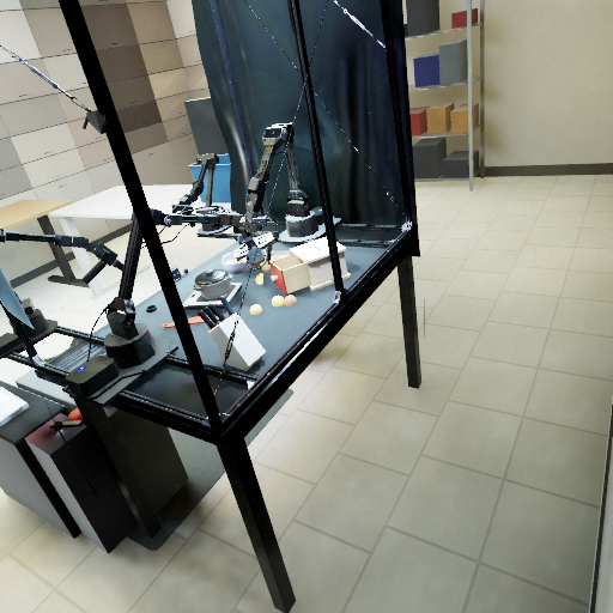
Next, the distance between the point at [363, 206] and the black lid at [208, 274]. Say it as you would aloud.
Seventy-five centimetres.
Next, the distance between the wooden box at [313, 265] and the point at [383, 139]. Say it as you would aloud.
Sixty centimetres.
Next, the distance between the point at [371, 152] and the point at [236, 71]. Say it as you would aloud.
Sixty-nine centimetres.
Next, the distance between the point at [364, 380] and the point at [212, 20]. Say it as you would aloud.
One hundred seventy-two centimetres.
